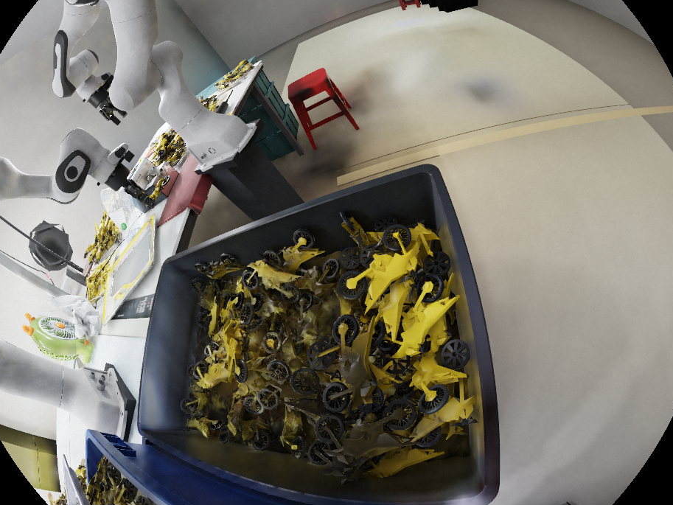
- Compute the depth of the motorcycle at (312, 281) in camera coordinates. (Unit: metres)
- Maybe 0.448 m.
- How far off is the spot at pixel (437, 132) from whoever took this picture? (Unit: metres)
- Its depth is about 1.403 m.
- What depth would a depth sensor at the camera report for the spot at pixel (264, 248)? (Unit: metres)
- Looks like 0.497 m.
- The motorcycle at (312, 281) from the spot at pixel (437, 132), distance? (Unit: metres)
- My estimate is 1.394 m.
